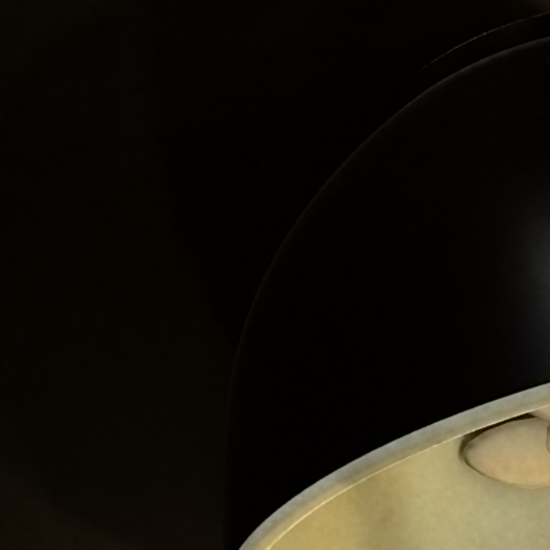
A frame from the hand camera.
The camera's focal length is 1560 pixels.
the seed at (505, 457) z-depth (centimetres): 24.4
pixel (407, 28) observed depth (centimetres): 24.4
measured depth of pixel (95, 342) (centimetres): 24.8
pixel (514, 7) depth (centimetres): 24.5
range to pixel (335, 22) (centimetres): 24.2
